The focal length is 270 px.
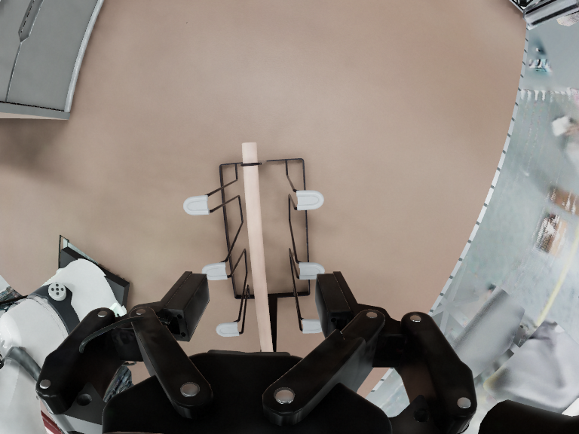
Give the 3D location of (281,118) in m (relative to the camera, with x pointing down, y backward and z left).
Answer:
(-0.153, -0.397, 0.012)

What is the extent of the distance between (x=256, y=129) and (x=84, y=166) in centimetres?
34.2

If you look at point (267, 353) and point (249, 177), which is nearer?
point (267, 353)

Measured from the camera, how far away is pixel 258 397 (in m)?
0.064

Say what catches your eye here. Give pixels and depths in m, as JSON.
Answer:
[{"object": "cup holder", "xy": [197, 204], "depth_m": 0.257}]

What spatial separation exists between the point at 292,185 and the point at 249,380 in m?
0.236

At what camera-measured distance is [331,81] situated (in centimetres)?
38.6

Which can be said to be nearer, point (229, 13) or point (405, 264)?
point (229, 13)

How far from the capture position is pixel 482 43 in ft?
1.195

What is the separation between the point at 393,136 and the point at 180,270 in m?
0.433

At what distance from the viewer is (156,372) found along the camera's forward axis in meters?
0.064

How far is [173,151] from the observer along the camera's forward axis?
402 millimetres

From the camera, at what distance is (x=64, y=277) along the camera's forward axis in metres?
0.349

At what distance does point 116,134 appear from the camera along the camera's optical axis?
15.40 inches

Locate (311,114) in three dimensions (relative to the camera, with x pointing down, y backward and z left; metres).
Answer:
(-0.160, -0.396, -0.035)

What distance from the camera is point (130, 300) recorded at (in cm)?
45.6

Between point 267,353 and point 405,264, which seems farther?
point 405,264

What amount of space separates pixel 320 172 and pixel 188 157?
0.213m
